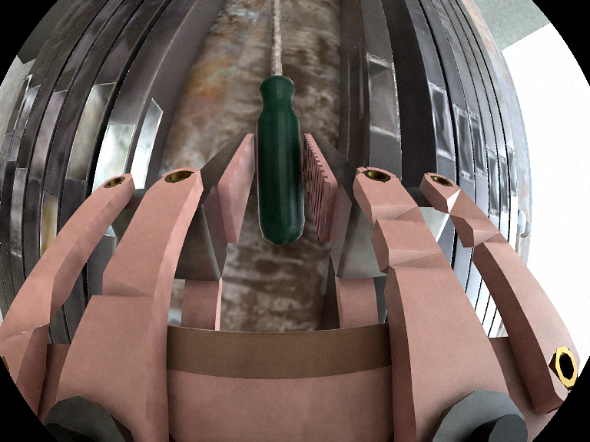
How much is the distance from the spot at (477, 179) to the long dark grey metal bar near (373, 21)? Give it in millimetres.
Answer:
122 millimetres.
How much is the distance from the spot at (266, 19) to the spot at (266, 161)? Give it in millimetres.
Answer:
131 millimetres.
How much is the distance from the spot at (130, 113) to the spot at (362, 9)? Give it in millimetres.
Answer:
146 millimetres.
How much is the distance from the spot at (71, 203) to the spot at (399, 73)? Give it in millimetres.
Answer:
223 millimetres.
